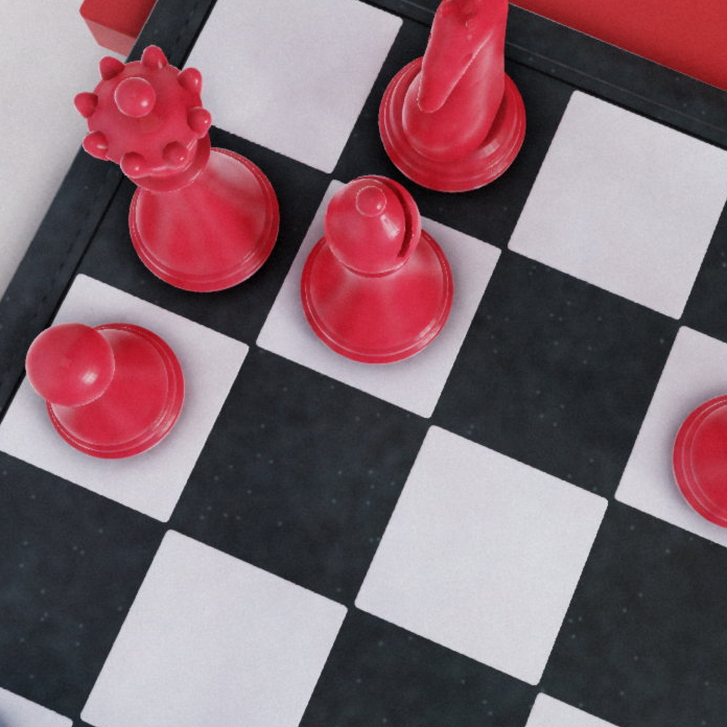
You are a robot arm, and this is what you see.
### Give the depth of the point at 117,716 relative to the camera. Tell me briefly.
It's 0.117m away.

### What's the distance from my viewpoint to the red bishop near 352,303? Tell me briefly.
Roughly 0.114m.

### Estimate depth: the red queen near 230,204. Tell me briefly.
The camera is 0.115m from the red queen near 230,204.

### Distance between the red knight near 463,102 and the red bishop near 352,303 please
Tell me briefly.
roughly 0.023m

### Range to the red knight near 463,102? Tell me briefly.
Depth: 0.110m.

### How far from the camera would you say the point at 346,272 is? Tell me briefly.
0.110m, roughly.

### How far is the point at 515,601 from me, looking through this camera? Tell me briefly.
Estimated at 0.118m.

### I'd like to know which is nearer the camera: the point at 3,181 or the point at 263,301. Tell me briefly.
Pretty sure it's the point at 263,301.

